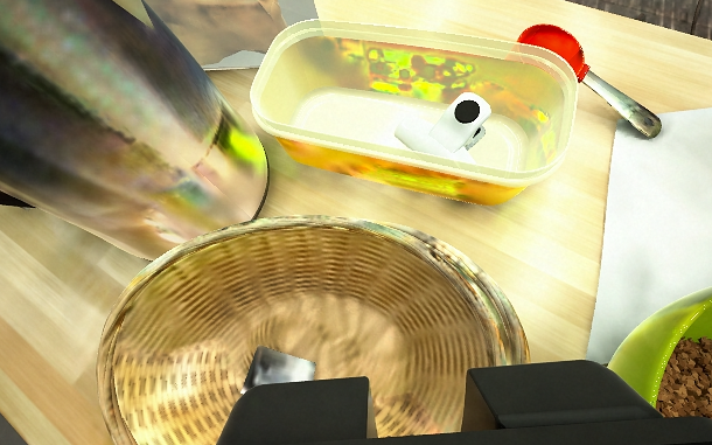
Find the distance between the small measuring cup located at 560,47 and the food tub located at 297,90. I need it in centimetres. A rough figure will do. 24 cm or so.
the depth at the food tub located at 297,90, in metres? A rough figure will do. About 0.31 m.
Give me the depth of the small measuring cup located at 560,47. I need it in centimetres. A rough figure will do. 29 cm or so.
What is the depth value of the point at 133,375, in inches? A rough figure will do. It's roughly 7 in from the lens.
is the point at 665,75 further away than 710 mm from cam No
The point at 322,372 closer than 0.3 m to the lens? Yes
